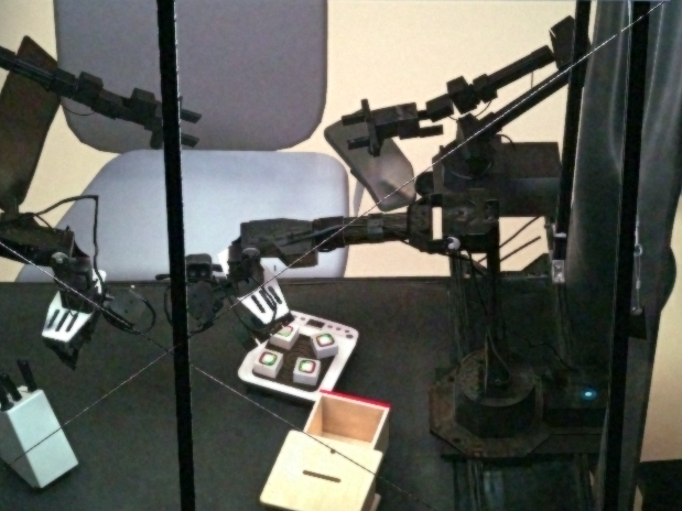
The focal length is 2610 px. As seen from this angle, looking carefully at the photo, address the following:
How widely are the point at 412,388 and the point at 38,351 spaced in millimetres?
611

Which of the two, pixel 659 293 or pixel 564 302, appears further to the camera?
pixel 564 302

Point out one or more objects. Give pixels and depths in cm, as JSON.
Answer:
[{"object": "white block", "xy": [301, 374], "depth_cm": 412.6}, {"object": "toy knife", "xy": [21, 363], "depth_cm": 397.8}, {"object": "white sushi slice", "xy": [325, 347], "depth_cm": 416.7}]

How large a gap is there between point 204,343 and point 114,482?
0.325 meters

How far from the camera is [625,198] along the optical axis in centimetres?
321.6

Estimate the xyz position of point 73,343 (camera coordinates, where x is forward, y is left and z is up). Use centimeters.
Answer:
(386.6, 39.7, -13.0)

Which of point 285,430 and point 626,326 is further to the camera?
point 285,430

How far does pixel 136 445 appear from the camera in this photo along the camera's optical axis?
4.090m

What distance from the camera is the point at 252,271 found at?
3.879 m

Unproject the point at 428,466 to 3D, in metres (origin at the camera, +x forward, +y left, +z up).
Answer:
(4.065, -0.136, -0.329)

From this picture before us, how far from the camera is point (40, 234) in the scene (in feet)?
12.435

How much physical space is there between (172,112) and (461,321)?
1286 mm

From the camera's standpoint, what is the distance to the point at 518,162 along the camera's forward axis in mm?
4459

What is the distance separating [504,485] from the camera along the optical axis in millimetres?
4042

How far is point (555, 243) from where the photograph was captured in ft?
14.102

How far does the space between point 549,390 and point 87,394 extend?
0.736 m

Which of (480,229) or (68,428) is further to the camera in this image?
(68,428)

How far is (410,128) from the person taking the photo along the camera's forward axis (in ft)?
14.219
